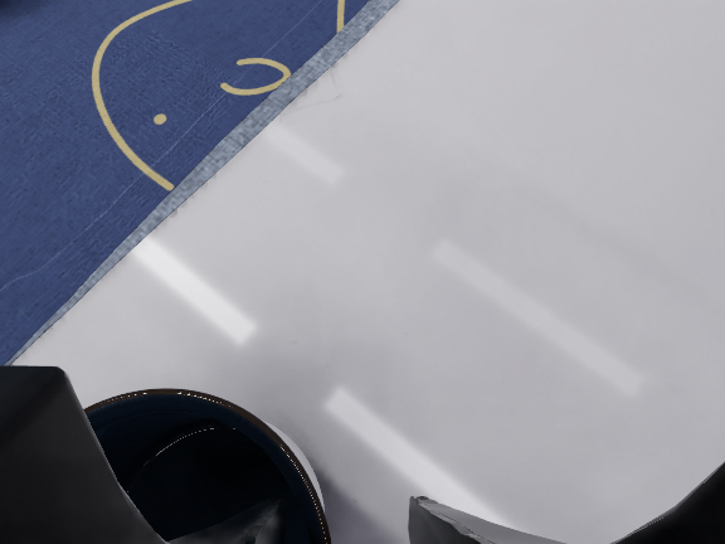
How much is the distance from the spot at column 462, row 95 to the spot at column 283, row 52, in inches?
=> about 4.1 in
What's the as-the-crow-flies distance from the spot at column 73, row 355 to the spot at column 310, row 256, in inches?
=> about 4.6 in
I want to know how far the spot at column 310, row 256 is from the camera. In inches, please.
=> about 8.8 in
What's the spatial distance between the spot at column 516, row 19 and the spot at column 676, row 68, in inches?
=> about 3.7 in
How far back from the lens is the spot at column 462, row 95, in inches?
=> about 10.2 in
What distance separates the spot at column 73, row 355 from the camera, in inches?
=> about 7.8 in
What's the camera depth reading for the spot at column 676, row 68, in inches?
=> about 10.8 in
